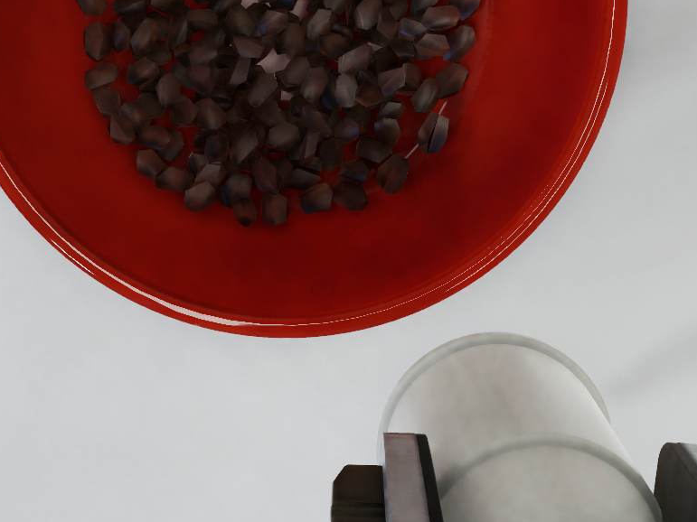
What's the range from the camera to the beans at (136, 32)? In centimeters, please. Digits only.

29.3

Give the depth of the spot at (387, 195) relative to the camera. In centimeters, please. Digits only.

29.9

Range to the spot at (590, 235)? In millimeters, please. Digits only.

319

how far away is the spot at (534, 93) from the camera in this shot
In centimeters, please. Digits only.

28.0

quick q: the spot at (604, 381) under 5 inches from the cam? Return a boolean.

False

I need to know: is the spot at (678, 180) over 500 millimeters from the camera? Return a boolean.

False

